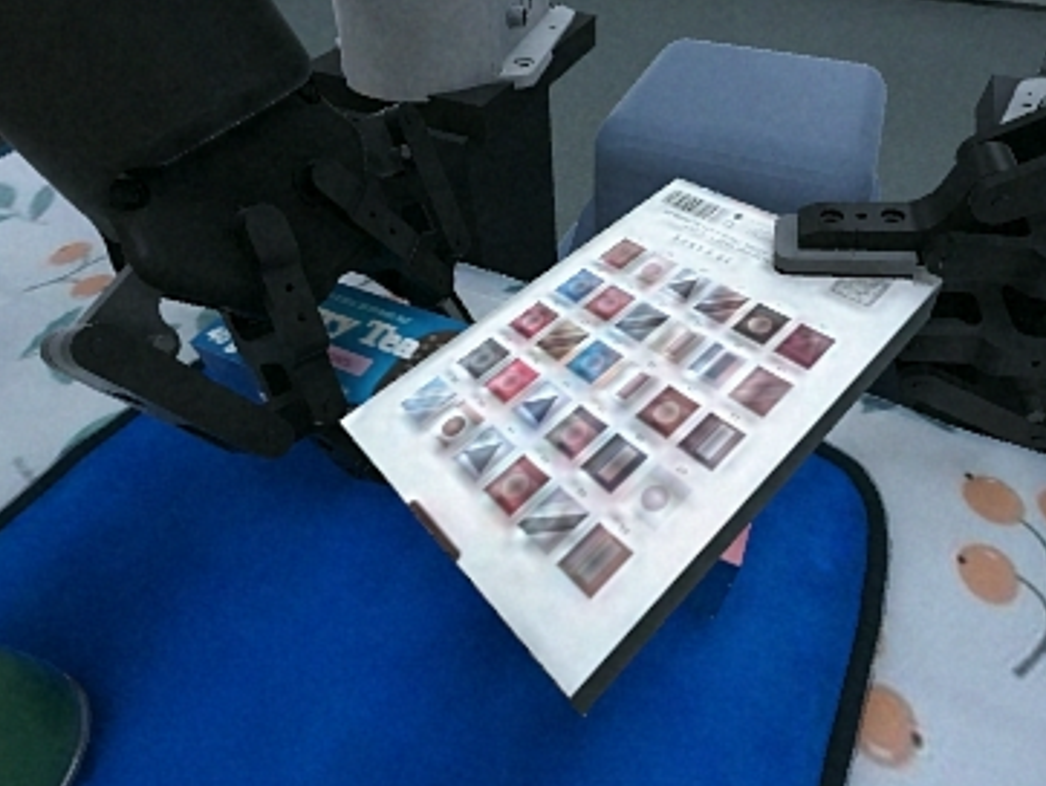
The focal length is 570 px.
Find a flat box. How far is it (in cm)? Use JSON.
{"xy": [631, 460], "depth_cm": 13.7}
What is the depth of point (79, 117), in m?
0.126
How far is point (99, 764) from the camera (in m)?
0.169
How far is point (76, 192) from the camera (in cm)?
13.8
